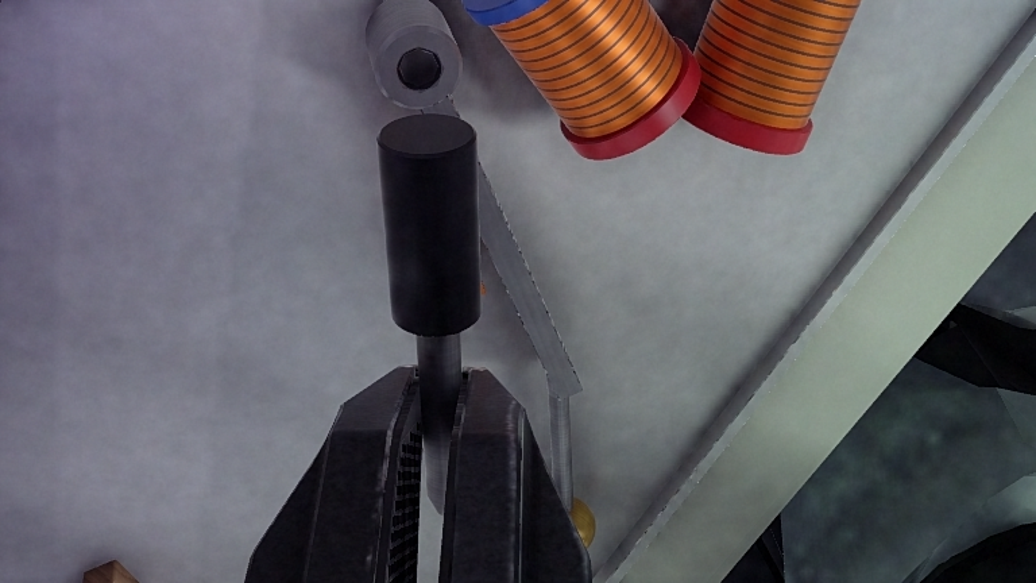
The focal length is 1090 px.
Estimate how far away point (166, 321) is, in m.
0.23
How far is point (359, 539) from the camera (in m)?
0.11
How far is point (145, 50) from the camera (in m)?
0.20
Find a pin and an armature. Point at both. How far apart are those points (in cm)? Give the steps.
Pin: pixel (414, 238), depth ~ 13.1 cm
Armature: pixel (495, 230), depth ~ 21.8 cm
Difference across the image ~ 1.0 cm
Depth difference = 21.8 - 13.1 = 8.7 cm
Total distance = sqrt(difference across the image**2 + depth difference**2) = sqrt(1.0**2 + 8.7**2) = 8.8 cm
